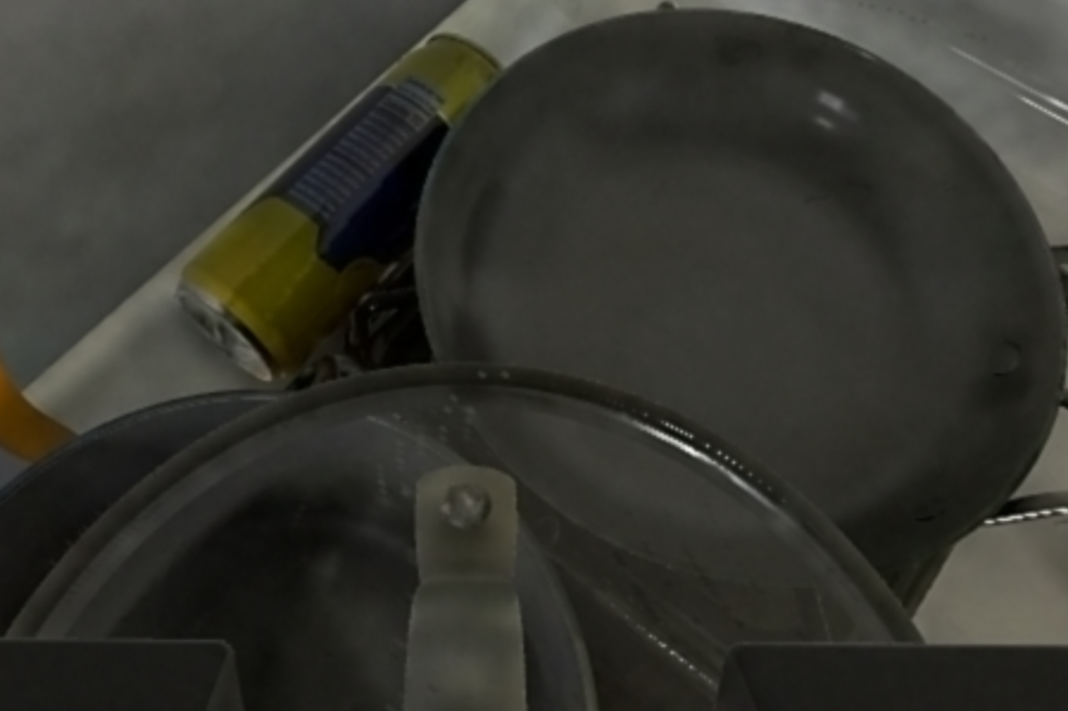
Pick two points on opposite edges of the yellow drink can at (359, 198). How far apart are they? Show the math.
Actual span ≈ 15.8 cm
Edges: (214, 344), (499, 59)
Apparent span = √((499 - 214)² + (344 - 59)²) = 403 px
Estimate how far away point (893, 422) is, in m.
0.344
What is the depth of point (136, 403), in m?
0.391
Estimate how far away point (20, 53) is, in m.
0.335
